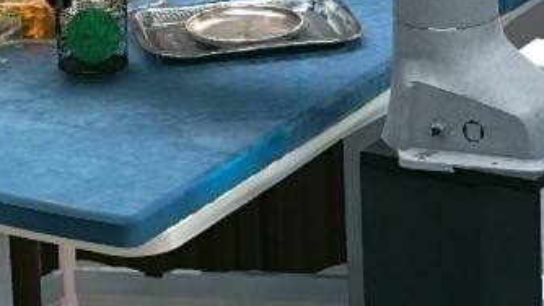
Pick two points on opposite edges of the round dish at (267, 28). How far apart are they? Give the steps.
Actual size ≈ 13.9 cm
Edge pixels: (186, 26), (300, 26)
Size in pixels = 300 - 186 = 114 px
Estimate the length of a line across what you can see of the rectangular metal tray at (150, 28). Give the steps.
Actual size ≈ 25.9 cm
Edge pixels: (137, 39), (354, 15)
Size in pixels = √((354 - 137)² + (39 - 15)²) = 218 px
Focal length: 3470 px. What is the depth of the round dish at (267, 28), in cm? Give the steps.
Depth = focal length · actual size / size in pixels = 3470 · 13.9 / 114 = 423.1 cm
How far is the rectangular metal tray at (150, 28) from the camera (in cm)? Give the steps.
Depth = focal length · actual size / size in pixels = 3470 · 25.9 / 218 = 412.3 cm
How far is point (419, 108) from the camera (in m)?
3.61
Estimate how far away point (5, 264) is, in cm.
380.5
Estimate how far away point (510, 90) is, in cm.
357.4
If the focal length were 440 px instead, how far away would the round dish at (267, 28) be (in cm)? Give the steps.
Depth = focal length · actual size / size in pixels = 440 · 13.9 / 114 = 53.6 cm
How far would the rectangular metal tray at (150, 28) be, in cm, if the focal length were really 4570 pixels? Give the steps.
Depth = focal length · actual size / size in pixels = 4570 · 25.9 / 218 = 542.9 cm
